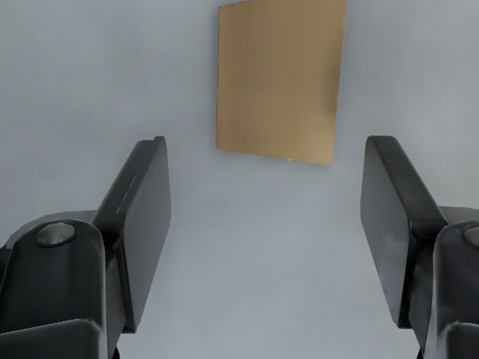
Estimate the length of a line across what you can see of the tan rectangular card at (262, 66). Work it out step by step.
Physical size: about 3.2 cm
Edges: (217, 63), (340, 73)
Apparent size = sqrt((340 - 217)^2 + (73 - 63)^2) = 123 px
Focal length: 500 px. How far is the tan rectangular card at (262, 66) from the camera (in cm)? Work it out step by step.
Distance from the camera = focal length * physical size / apparent size = 500 * 3.2 / 123 = 13.0 cm
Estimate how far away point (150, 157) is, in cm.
9.6
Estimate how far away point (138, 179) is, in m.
0.09
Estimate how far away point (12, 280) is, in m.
0.06
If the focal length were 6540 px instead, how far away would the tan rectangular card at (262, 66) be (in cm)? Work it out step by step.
Distance from the camera = focal length * physical size / apparent size = 6540 * 3.2 / 123 = 170.1 cm
